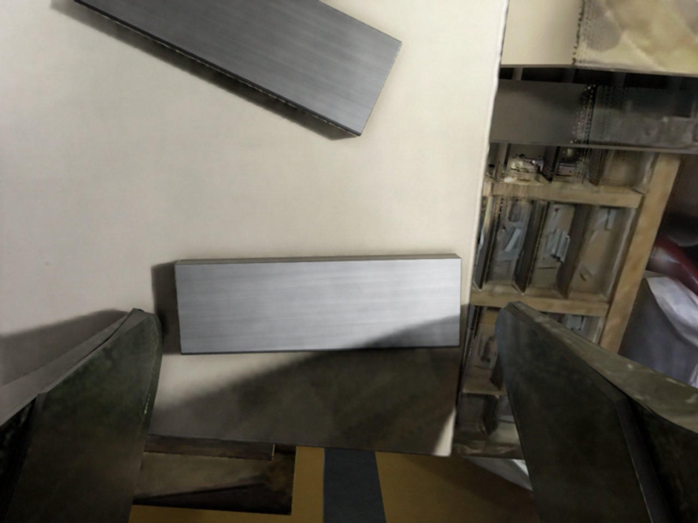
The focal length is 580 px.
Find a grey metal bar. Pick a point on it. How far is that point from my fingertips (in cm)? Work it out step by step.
Where the fingertips would meet: at (326, 302), depth ≈ 14.0 cm
Grey metal bar: at (389, 311), depth ≈ 14.4 cm
Ahead = object depth - fingertip depth = 14.4 - 14.0 = 0.4 cm
Right of the fingertips ≈ 1.5 cm
Down from the fingertips ≈ 0.2 cm
Distance = √(ahead² + right² + down²) = √(0.4² + 1.5² + 0.2²) = 1.6 cm
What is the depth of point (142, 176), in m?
0.141
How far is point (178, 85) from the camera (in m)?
0.138
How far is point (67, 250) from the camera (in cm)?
14.4
